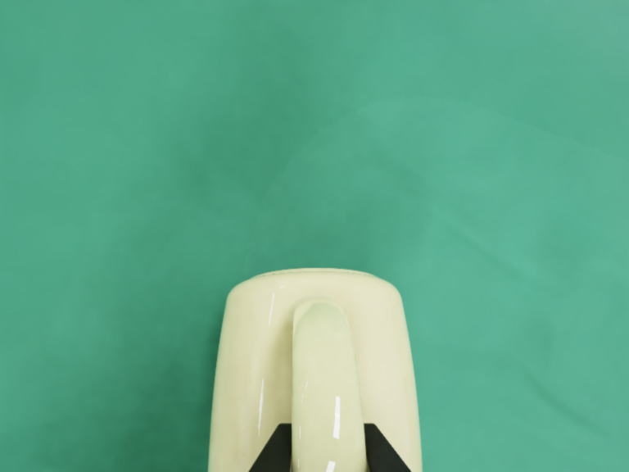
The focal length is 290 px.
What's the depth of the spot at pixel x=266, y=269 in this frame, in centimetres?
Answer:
19.8 centimetres
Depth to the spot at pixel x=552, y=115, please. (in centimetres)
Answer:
25.1 centimetres
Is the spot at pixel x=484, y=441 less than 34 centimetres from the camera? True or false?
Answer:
true
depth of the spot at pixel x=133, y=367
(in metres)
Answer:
0.175 metres
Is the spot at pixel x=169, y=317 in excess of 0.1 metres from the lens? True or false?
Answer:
true
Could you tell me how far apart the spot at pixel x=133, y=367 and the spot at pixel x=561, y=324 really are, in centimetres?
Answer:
30.9 centimetres
